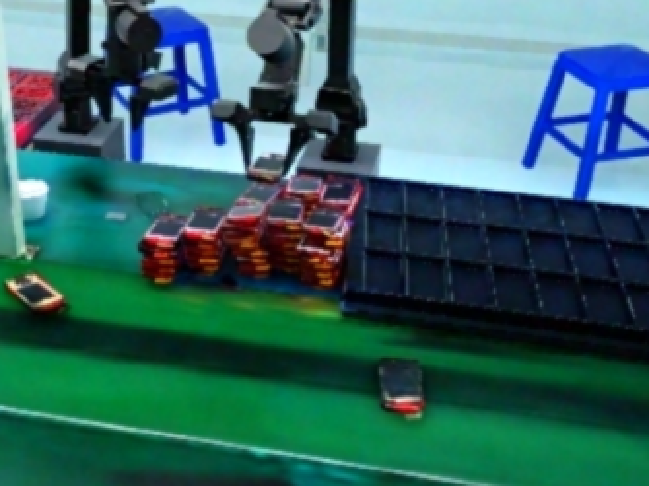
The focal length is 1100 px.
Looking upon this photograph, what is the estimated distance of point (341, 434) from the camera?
137.2 cm

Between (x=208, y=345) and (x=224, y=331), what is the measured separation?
1.58 inches

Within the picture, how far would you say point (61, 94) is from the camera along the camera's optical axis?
2.07m

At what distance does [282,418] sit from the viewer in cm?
139.3

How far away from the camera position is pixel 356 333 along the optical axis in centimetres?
157.0

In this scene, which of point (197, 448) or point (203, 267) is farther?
point (203, 267)

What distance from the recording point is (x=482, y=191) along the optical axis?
1.88 meters

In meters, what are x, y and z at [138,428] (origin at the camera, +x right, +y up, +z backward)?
(-0.232, -0.232, -1.361)

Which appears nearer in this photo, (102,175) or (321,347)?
(321,347)

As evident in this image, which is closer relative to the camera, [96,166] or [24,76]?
[96,166]

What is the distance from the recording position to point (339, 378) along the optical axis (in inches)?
58.07

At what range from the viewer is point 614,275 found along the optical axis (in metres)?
1.66

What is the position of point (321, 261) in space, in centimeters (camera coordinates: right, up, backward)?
(-0.5, -2.8, -164.4)

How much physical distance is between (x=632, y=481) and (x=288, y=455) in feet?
1.34

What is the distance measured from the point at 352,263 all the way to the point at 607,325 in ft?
1.22

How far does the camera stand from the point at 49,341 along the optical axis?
1515 mm

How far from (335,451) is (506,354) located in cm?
32.6
